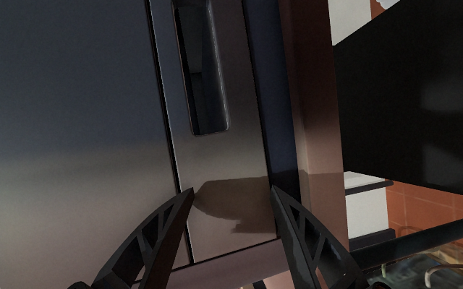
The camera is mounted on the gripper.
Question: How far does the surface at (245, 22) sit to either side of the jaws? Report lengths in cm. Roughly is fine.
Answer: Approximately 1cm to the right.

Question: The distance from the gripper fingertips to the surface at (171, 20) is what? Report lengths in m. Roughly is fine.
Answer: About 0.13m straight-line.

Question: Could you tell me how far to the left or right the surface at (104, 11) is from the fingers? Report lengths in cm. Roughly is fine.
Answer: Should be 8cm to the left.

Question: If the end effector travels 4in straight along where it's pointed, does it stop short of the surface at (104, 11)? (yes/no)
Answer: no

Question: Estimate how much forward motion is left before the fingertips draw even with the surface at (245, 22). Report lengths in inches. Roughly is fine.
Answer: The surface at (245, 22) is 3in ahead.

